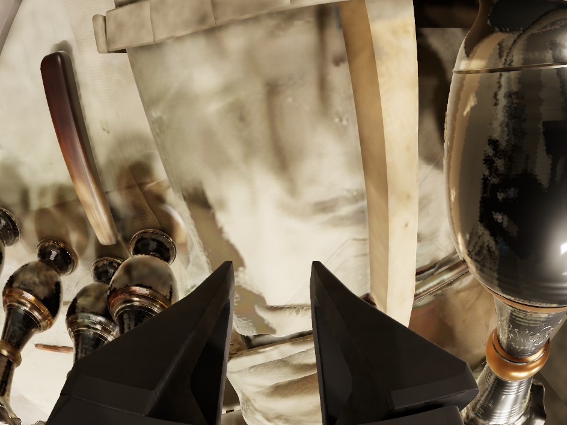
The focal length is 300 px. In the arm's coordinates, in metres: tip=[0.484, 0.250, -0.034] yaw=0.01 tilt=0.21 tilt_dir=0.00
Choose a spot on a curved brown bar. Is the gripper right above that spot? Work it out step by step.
Curved brown bar: at (60, 110)
Where the gripper would land: (258, 228)
Offset right in the image ≈ -0.216 m
Offset up in the image ≈ 0.039 m
Image right, in the arm's axes = (cos(yaw), sin(yaw)) = (cos(0.01), sin(0.01)) = (1.000, 0.010)
Image up, in the arm's axes = (-sin(yaw), cos(yaw)) = (-0.010, 1.000)
Move = offset right · image right + offset up · image up = -0.216 · (1.000, 0.010) + 0.039 · (-0.010, 1.000) = (-0.216, 0.037) m
New position = tip + move = (0.484, 0.250) + (-0.216, 0.037) = (0.268, 0.287) m
Distance to move = √((-0.216)² + 0.037²) = 0.219 m
Lined up (within 0.02 m)? 0.219 ≥ 0.02, so no
